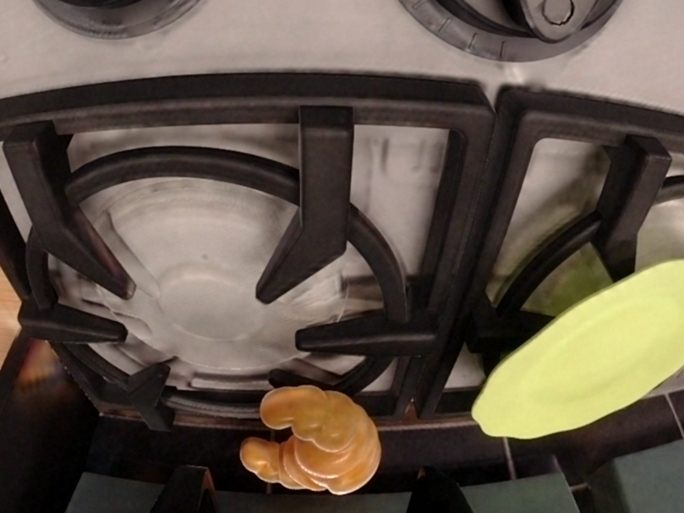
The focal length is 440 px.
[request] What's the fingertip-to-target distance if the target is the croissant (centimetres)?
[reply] The croissant is 1.8 centimeters away.
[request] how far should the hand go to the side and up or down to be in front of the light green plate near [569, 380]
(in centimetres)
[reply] The offset is 8.7 centimeters right and 0.9 centimeters up.
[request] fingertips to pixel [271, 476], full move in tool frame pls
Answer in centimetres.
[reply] The hand-frame displacement from the fingertips to pixel [271, 476] is 1.7 centimeters left, 3.8 centimeters down and 3.1 centimeters forward.
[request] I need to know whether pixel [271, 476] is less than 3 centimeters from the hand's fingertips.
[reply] No.
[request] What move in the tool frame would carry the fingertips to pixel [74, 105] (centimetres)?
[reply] In the end effector's own frame, reaching pixel [74, 105] takes a move of 5.1 centimeters left, 9.9 centimeters up and 1.8 centimeters forward.
